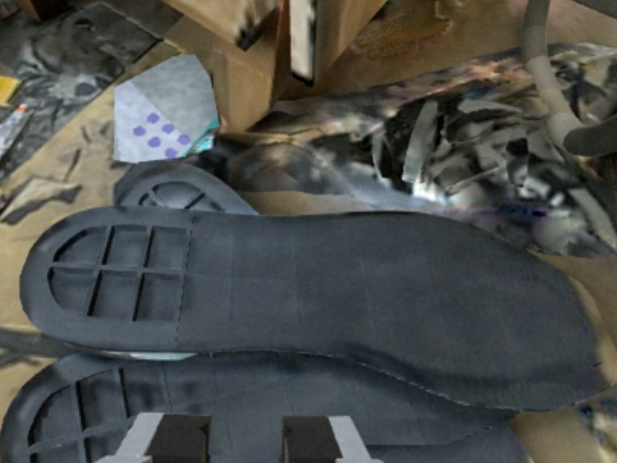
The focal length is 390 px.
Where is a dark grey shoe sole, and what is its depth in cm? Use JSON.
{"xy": [108, 261], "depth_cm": 18.3}
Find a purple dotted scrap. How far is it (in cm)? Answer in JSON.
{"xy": [150, 127], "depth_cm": 26.1}
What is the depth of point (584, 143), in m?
0.215
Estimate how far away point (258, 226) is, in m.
0.198
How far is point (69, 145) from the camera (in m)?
0.254
